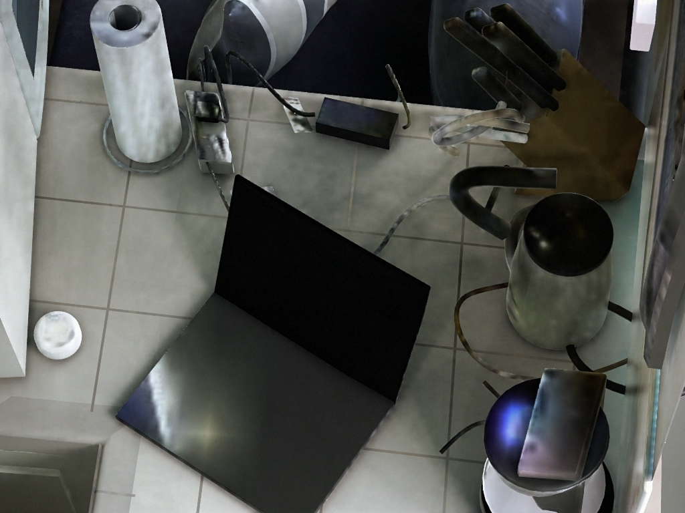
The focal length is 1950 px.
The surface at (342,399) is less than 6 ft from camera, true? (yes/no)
no
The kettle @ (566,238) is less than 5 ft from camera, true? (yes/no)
no
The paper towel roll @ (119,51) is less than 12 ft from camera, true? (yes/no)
yes
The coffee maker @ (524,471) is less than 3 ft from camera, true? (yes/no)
no
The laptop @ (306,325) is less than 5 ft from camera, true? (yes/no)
no
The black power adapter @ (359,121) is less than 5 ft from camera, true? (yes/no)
no
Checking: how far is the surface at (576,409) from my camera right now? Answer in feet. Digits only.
7.2
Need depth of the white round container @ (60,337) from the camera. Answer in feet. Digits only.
8.2
